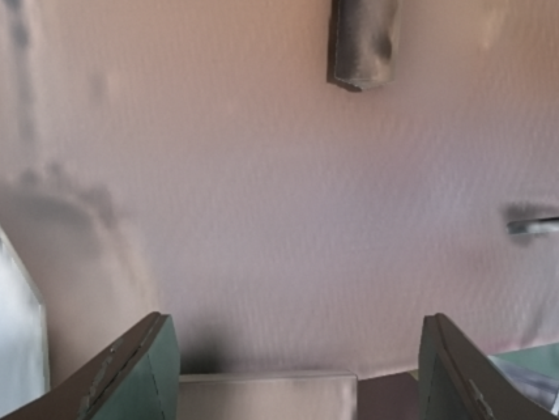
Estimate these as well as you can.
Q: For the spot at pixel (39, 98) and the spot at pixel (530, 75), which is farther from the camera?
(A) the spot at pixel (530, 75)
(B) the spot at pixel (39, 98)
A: (A)
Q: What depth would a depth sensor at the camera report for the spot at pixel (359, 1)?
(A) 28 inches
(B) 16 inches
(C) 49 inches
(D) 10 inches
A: (D)
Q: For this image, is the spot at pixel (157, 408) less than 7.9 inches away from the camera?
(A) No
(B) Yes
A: (B)
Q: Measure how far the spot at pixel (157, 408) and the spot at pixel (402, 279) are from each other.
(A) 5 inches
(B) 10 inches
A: (A)
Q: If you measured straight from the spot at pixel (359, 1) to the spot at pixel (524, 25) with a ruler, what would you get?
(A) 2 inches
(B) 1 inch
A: (A)
